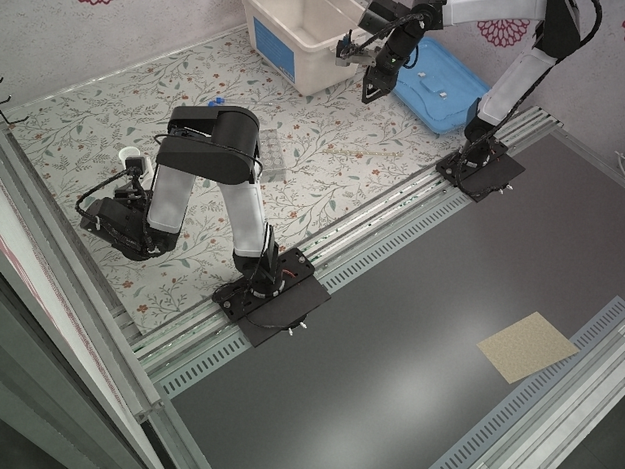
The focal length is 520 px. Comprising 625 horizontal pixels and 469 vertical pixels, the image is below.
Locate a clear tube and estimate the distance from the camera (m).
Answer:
(226,100), 1.329 m

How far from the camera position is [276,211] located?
1150 mm

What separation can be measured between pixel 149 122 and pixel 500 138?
882 millimetres

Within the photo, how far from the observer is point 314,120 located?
133.0cm

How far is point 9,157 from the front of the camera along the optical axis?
688 mm

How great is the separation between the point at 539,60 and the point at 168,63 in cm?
93.3

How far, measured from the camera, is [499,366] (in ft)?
3.179

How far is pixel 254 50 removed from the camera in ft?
4.854

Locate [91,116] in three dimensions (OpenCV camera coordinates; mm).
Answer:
(-539, -289, 1278)

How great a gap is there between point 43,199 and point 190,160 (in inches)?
24.40

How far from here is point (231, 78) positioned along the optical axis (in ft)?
4.597

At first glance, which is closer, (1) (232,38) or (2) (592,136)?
(2) (592,136)

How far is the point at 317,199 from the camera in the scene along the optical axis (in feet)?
3.866

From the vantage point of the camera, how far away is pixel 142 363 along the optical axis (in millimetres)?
936

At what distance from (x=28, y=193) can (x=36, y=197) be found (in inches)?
0.55

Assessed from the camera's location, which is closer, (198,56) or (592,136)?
(592,136)

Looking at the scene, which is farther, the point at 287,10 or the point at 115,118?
the point at 287,10

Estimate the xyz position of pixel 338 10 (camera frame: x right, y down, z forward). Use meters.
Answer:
(0.069, -0.600, 1.402)
